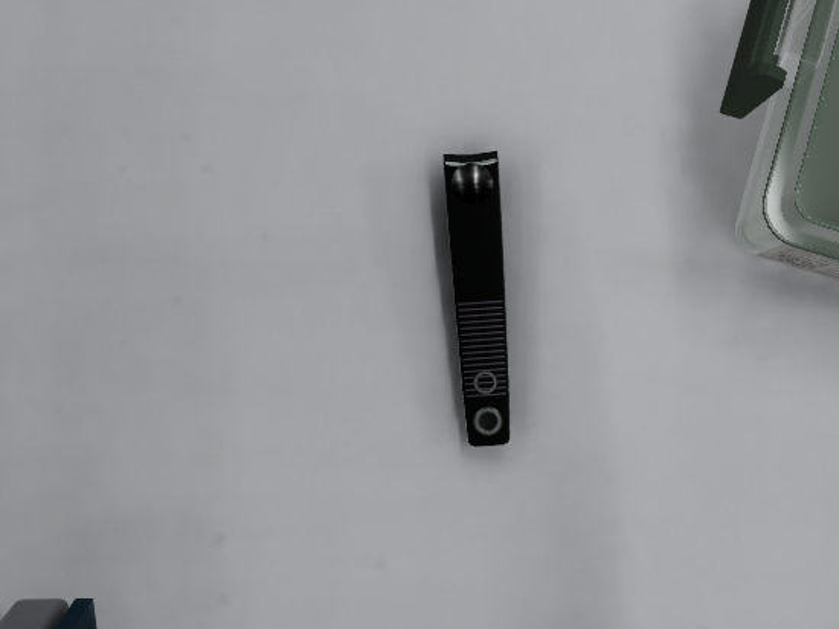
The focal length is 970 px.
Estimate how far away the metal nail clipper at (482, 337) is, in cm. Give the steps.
Actual span: about 5.6 cm
Endpoints: (470, 154), (489, 445)
Span in the image = sqrt((489 - 470)^2 + (445 - 154)^2) = 292 px
Depth = focal length * actual span / span in the image = 970 * 5.6 / 292 = 18.6 cm
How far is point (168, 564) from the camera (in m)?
0.19
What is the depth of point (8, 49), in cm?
19.9
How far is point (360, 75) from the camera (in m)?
0.20
